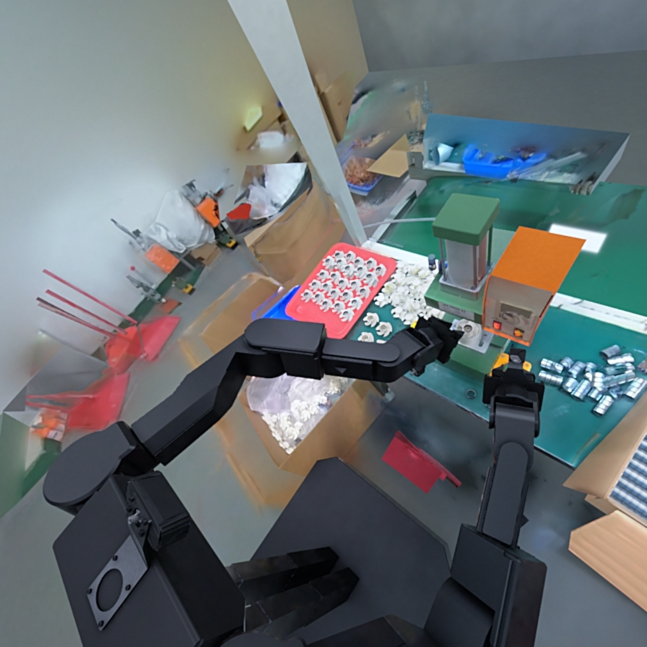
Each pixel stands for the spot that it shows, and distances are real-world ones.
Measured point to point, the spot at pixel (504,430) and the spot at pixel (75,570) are 65 centimetres apart.
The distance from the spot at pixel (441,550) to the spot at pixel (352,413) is 57 centimetres.
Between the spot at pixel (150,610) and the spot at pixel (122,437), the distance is 26 centimetres.
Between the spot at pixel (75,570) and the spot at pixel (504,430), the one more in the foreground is the spot at pixel (75,570).
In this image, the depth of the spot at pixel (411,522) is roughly 114 centimetres.
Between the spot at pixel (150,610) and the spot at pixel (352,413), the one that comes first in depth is the spot at pixel (150,610).
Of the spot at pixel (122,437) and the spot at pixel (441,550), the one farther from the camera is the spot at pixel (441,550).
